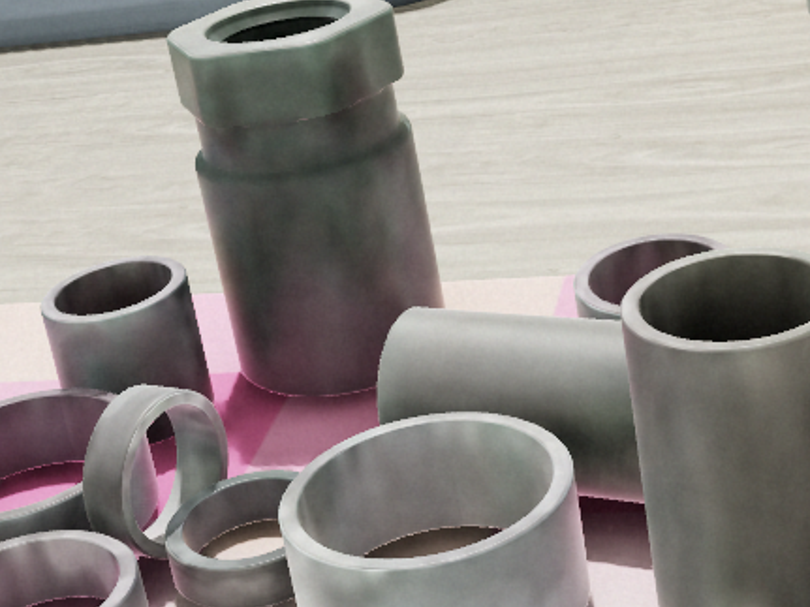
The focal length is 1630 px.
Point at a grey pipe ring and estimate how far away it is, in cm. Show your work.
Location: (470, 594)
Opposite edges: (291, 582), (582, 524)
Apparent span = sqrt((582 - 291)^2 + (582 - 524)^2) = 297 px
True span: about 3.2 cm
Depth = focal length * true span / apparent span = 1630 * 3.2 / 297 = 17.6 cm
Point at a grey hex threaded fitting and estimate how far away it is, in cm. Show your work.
Location: (331, 299)
Opposite edges: (206, 217), (418, 169)
Apparent span = sqrt((418 - 206)^2 + (217 - 169)^2) = 217 px
True span: about 3.2 cm
Depth = focal length * true span / apparent span = 1630 * 3.2 / 217 = 24.0 cm
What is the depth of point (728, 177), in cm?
109.5
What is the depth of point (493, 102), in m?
1.344
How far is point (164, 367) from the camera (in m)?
0.231
